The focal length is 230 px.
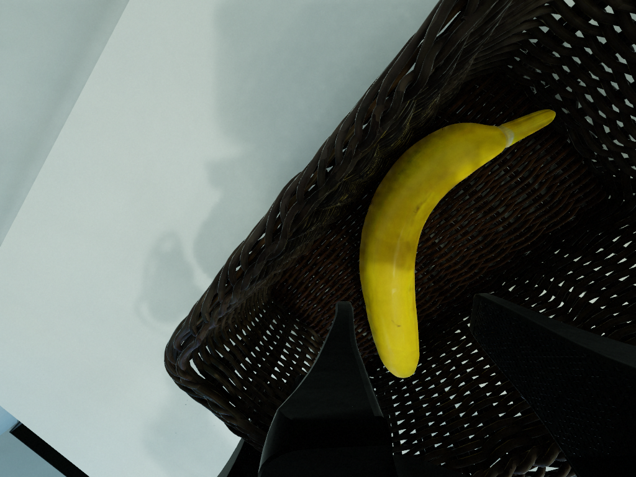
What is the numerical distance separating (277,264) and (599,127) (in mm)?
196

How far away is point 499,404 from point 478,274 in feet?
0.272

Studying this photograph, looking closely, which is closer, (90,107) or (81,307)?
(90,107)

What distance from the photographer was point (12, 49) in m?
0.162

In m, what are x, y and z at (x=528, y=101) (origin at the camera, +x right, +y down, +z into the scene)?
(0.128, -0.083, 0.141)

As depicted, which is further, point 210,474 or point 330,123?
point 210,474

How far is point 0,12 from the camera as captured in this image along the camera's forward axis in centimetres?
14.5

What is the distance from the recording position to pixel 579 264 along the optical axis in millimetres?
150

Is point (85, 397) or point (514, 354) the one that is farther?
point (85, 397)

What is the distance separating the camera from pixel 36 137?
21.9 centimetres

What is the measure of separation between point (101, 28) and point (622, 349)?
1.147 ft

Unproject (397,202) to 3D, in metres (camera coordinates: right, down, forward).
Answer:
(0.046, -0.021, 0.135)

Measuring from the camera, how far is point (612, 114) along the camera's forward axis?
0.390ft

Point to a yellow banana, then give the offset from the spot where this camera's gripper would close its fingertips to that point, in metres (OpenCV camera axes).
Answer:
(378,266), offset (-0.006, -0.019, 0.032)

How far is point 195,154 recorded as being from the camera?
20.2cm

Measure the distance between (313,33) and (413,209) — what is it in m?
0.141

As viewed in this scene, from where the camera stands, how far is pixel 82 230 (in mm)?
247

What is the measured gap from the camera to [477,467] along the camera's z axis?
136 mm
